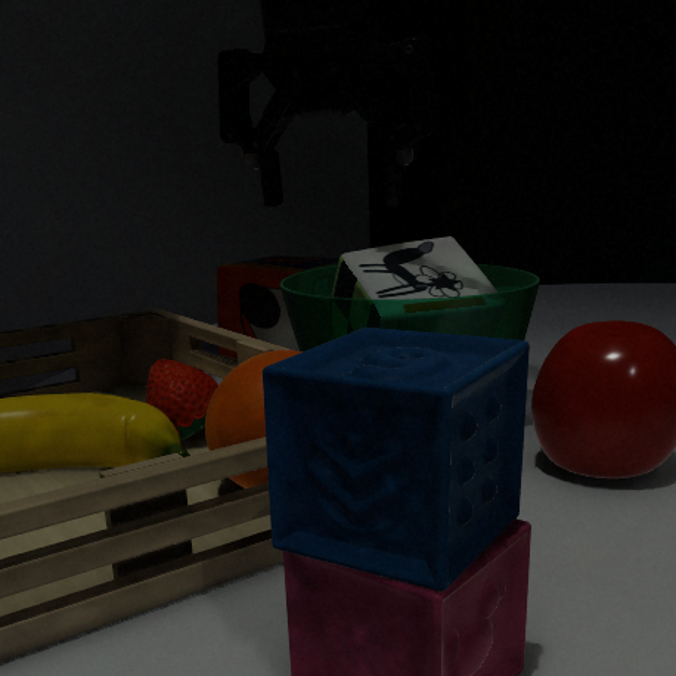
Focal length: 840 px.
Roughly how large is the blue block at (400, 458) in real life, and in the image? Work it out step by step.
Real size ≈ 7.6 cm
Edge pixels: (267, 450), (522, 466)
Apparent size = √((522 - 267)² + (466 - 450)²) = 256 px
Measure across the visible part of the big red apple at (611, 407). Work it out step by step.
Real size ≈ 8.1 cm
Edge pixels: (611, 320), (611, 478)
Apparent size = 478 - 320 = 158 px
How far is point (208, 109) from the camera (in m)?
1.328
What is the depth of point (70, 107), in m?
1.207
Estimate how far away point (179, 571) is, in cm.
31.6
